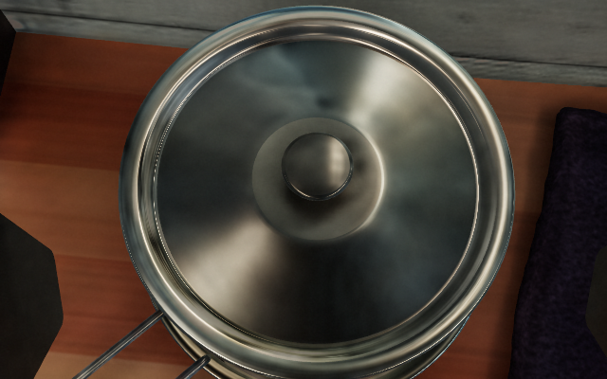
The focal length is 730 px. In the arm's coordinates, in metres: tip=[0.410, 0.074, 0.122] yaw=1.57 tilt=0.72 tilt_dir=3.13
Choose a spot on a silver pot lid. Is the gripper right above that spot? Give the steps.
Silver pot lid: pixel (402, 184)
Where the gripper would land: (312, 337)
Error right in the image ≈ 0.022 m
Error up in the image ≈ 0.036 m
Image right, in the arm's axes = (cos(yaw), sin(yaw)) = (cos(1.57), sin(1.57)) = (0.001, 1.000)
Image up, in the arm's axes = (-sin(yaw), cos(yaw)) = (-1.000, 0.001)
Move = error right × image right + error up × image up = 0.022 × (0.001, 1.000) + 0.036 × (-1.000, 0.001) = (-0.036, 0.022) m
New position = tip + move = (0.410, 0.074) + (-0.036, 0.022) = (0.374, 0.096) m
Length of the move = √((-0.036)² + 0.022²) = 0.042 m
Lined up (within 0.02 m)? 0.042 ≥ 0.02, so no
